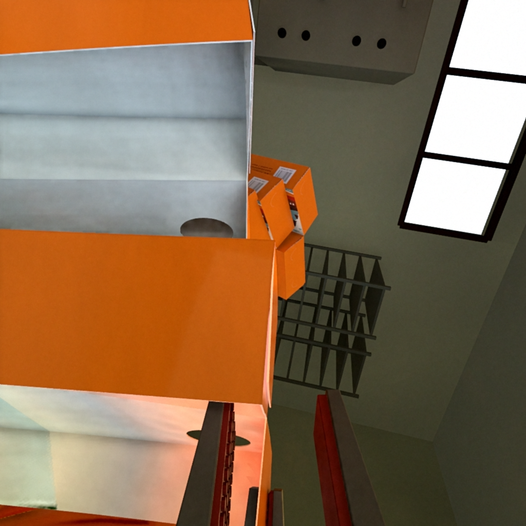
The horizontal offset in the image from the tool tip to the box seen at (289, 261) is 3.4cm right.
The lateral move that lines the hand up with the spot at (24, 195) is 15.9cm left.
Reaching the spot at (9, 37) means the fingers travel 10.2cm left, 11.8cm up and 7.9cm forward.
Along the gripper's own axes, the spot at (13, 244) is offset from the fingertips by 8.8cm left, 5.5cm up and 2.5cm forward.
Along where the gripper points, the separation between its tips and the box seen at (289, 261) is 37.2cm.
